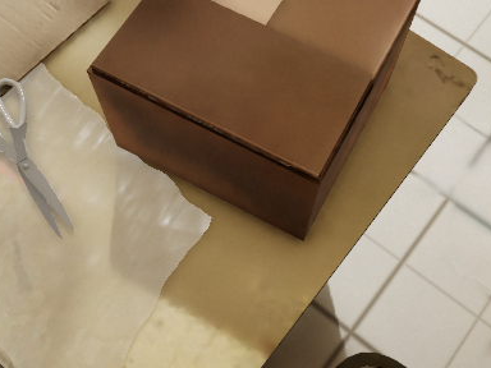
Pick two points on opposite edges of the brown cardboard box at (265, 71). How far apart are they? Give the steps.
Real size ≈ 24.6 cm
Endpoints: (136, 5), (366, 123)
Size in pixels = sqrt((366 - 136)^2 + (123 - 5)^2) = 259 px
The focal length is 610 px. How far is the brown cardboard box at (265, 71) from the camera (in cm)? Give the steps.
Distance = focal length * real size / size in pixels = 610 * 24.6 / 259 = 57.9 cm
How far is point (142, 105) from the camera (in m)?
0.563
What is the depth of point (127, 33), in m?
0.568
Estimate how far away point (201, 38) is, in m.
0.568
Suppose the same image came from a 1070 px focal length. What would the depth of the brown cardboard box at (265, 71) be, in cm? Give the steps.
Distance = focal length * real size / size in pixels = 1070 * 24.6 / 259 = 101.6 cm
